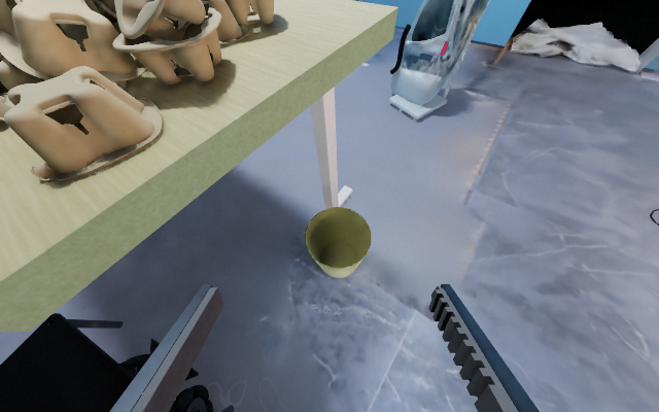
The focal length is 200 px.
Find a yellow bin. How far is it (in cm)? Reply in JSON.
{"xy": [338, 243], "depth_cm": 91.5}
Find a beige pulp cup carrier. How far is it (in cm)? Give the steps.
Pixel: (81, 155)
Endpoints: (68, 71), (99, 170)
Size in the image = √((99 - 68)² + (170 - 71)²) = 104 px
Actual size ≈ 9.3 cm
Distance from the camera = focal length · actual size / size in the image = 200 · 9.3 / 104 = 17.9 cm
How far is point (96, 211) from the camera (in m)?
0.157
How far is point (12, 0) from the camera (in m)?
0.202
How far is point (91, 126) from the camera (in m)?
0.175
